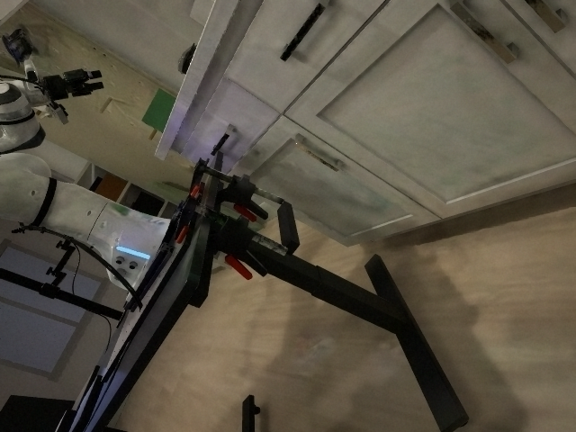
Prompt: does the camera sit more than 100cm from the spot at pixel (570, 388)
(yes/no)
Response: no

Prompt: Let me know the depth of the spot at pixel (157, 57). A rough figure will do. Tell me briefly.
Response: 171cm.

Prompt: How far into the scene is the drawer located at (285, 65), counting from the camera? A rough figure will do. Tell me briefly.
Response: 72cm from the camera.

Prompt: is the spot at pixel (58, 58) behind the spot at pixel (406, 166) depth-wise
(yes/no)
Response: yes

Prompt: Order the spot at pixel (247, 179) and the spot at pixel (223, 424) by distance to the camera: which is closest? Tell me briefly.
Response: Looks like the spot at pixel (247, 179).

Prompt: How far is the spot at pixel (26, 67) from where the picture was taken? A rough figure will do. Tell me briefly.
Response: Maybe 103cm.

